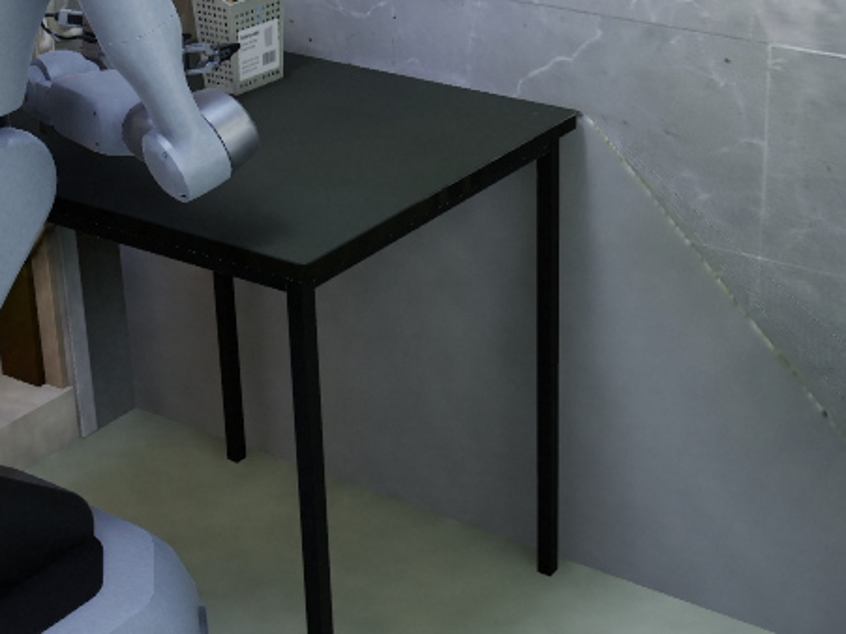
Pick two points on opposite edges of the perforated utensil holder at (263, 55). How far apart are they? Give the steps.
Actual size ≈ 12.7 cm
Opposite edges: (197, 35), (283, 22)
Apparent size = √((283 - 197)² + (35 - 22)²) = 87 px
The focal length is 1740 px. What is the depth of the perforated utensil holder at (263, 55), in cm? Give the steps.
Depth = focal length × actual size / apparent size = 1740 × 12.7 / 87 = 254.0 cm
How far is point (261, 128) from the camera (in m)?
2.32
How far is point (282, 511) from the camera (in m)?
2.80
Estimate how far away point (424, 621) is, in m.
2.53
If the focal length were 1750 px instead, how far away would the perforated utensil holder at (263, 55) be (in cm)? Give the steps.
Depth = focal length × actual size / apparent size = 1750 × 12.7 / 87 = 255.5 cm
